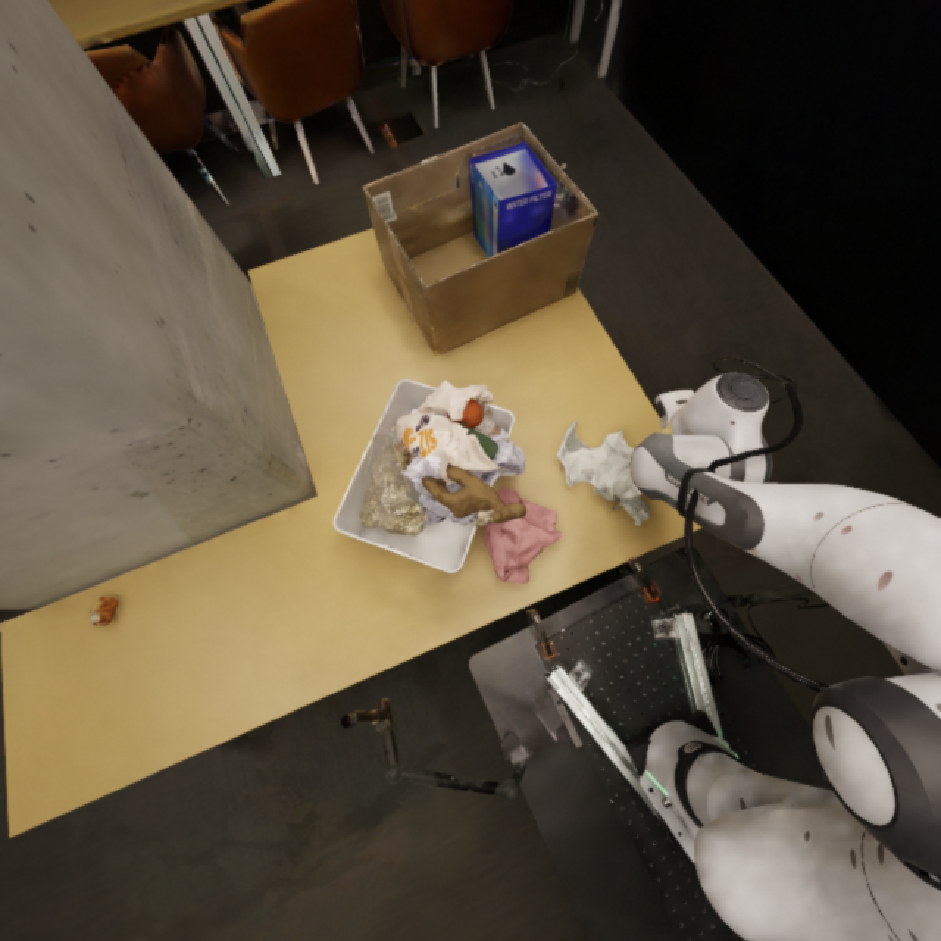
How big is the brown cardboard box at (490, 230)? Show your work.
Real span ≈ 53.4 cm
Endpoints: (389, 276), (580, 190)
Span in the image = sqrt((580 - 389)^2 + (276 - 190)^2) = 209 px
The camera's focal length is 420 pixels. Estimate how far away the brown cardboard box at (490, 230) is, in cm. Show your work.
Depth = focal length * real span / span in the image = 420 * 53.4 / 209 = 107.3 cm
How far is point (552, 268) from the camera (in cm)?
108.6
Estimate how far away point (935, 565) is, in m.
0.298
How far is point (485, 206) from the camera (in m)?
1.118
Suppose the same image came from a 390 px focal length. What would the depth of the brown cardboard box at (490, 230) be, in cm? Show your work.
Depth = focal length * real span / span in the image = 390 * 53.4 / 209 = 99.6 cm
